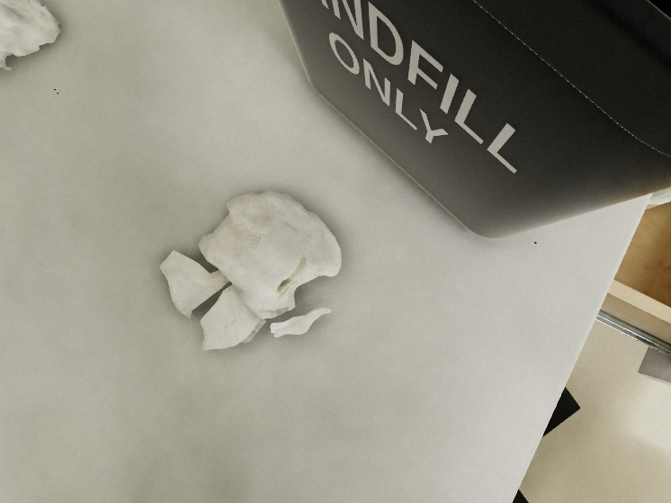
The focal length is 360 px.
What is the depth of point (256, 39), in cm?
22.7
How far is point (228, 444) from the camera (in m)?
0.207
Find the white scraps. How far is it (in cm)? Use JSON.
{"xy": [283, 246], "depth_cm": 19.0}
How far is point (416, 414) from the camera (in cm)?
20.8
